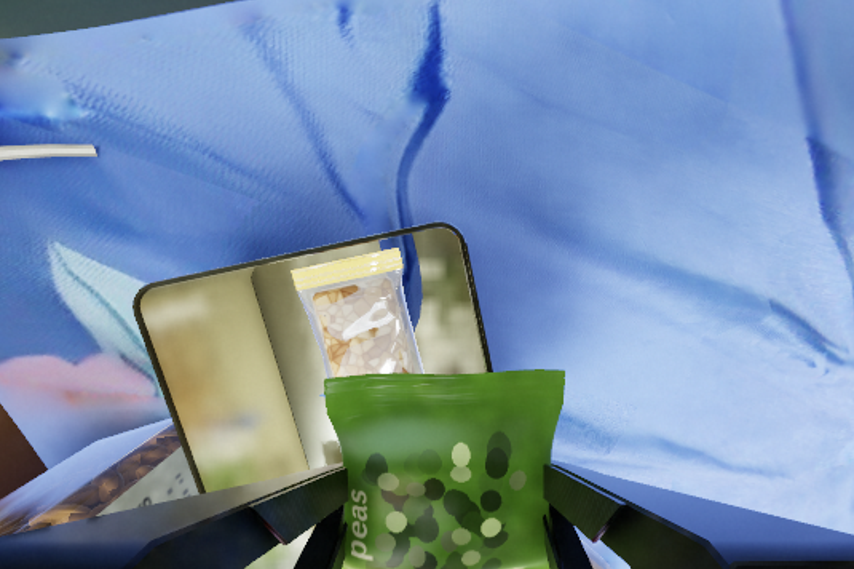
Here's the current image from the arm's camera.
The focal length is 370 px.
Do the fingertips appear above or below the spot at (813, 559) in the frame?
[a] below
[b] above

[b] above

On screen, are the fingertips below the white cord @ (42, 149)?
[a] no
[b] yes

[b] yes

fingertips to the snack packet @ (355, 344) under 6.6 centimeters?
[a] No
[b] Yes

[a] No

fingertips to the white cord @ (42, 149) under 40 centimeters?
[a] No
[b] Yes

[b] Yes

